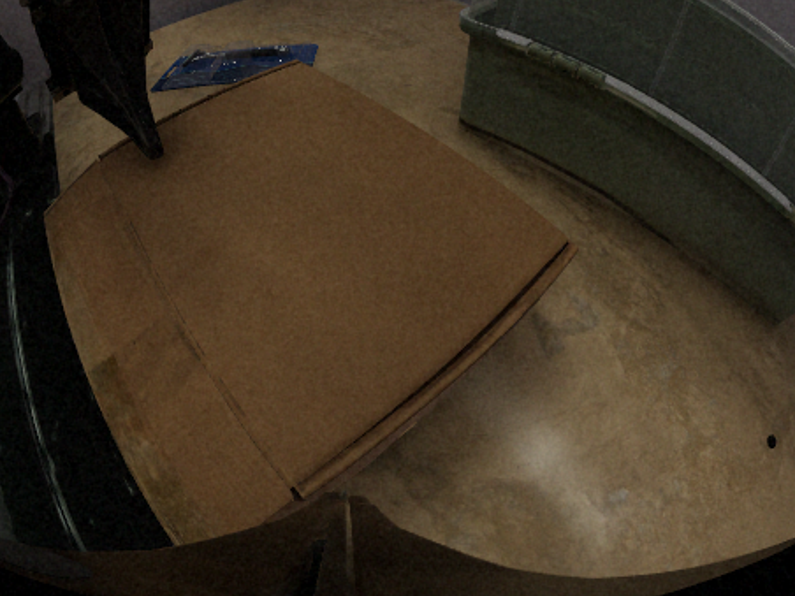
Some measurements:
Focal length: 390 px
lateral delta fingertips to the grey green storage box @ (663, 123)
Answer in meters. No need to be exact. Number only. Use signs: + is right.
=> 0.22
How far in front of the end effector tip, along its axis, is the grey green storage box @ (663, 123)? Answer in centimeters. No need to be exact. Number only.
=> 16
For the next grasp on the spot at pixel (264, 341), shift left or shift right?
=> left
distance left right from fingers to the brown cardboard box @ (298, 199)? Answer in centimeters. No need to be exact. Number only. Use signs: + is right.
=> -3
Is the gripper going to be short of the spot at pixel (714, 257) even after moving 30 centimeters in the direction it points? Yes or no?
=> no
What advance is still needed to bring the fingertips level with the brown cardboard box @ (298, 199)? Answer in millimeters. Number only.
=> 146
